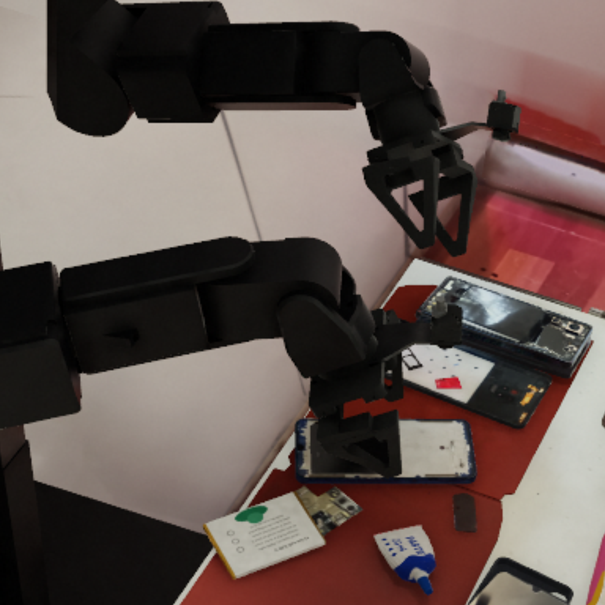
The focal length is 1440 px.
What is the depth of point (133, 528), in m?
1.929
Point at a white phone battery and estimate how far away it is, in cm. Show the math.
Position in the image: (256, 544)
Endpoints: (217, 552), (310, 516)
Apparent span = sqrt((310 - 217)^2 + (552 - 516)^2) = 100 px
Physical span ≈ 8.5 cm
Depth = focal length * physical span / apparent span = 1440 * 8.5 / 100 = 122.4 cm
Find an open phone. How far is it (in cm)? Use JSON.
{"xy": [528, 322], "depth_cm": 145.2}
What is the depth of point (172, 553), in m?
1.905
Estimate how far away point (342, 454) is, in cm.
118.8
